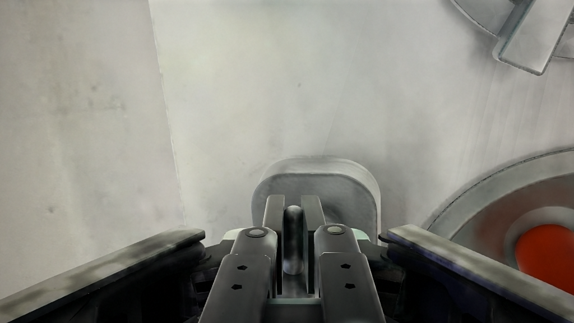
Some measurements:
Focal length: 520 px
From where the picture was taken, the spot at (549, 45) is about 177 mm away.
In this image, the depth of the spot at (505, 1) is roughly 188 mm.
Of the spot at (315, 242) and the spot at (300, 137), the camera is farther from the spot at (300, 137).
